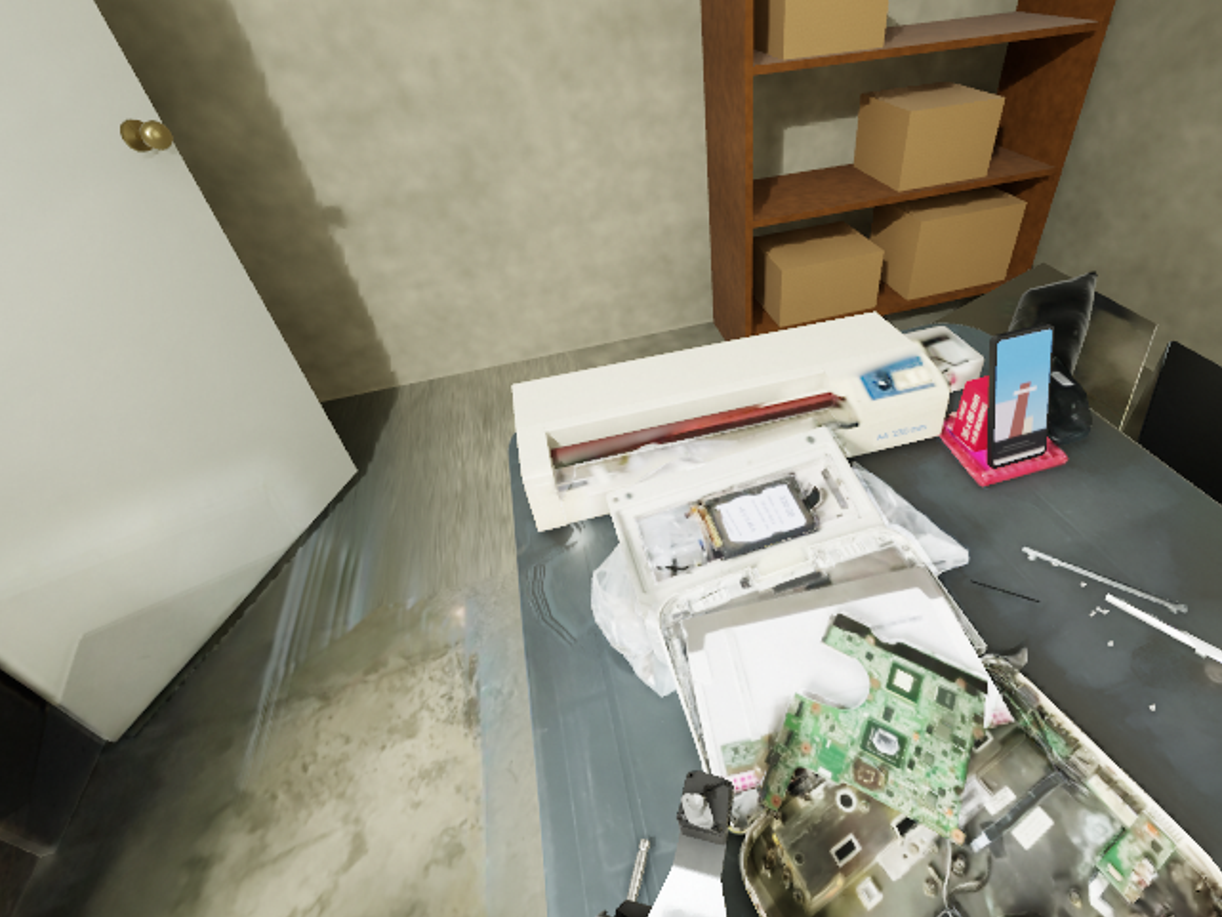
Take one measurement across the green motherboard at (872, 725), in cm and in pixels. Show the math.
Real size: about 14.4 cm
Edge pixels: (787, 708), (974, 745)
Size in the image = sqrt((974 - 787)^2 + (745 - 708)^2) = 191 px
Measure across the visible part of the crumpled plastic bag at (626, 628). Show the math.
Real size: about 11.5 cm
Edge pixels: (602, 562), (647, 684)
Size in the image = sqrt((647 - 602)^2 + (684 - 562)^2) = 130 px
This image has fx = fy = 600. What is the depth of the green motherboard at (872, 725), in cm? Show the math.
Depth = focal length * real size / size in the image = 600 * 14.4 / 191 = 45.2 cm
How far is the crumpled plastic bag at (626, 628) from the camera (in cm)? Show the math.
Depth = focal length * real size / size in the image = 600 * 11.5 / 130 = 53.1 cm
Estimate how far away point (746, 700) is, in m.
0.50
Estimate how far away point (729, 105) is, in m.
1.75
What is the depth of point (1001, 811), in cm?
45.1
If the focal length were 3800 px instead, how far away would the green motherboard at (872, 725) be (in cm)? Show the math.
Depth = focal length * real size / size in the image = 3800 * 14.4 / 191 = 286.5 cm
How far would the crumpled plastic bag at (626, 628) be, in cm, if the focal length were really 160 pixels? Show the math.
Depth = focal length * real size / size in the image = 160 * 11.5 / 130 = 14.2 cm
